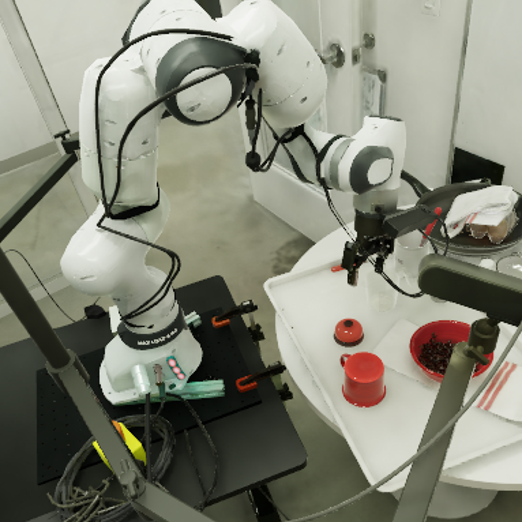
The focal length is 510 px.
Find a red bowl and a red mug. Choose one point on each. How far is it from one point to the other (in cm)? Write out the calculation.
Red bowl: at (451, 327), depth: about 111.4 cm
Red mug: at (359, 383), depth: about 101.6 cm
Gap across the image: about 24.7 cm
Depth gap = 111.4 - 101.6 = 9.8 cm
Distance = sqrt(gap across the image^2 + depth gap^2) = sqrt(24.7^2 + 9.8^2) = 26.6 cm
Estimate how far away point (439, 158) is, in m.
1.853
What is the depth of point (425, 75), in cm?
173.0
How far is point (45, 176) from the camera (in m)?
1.257
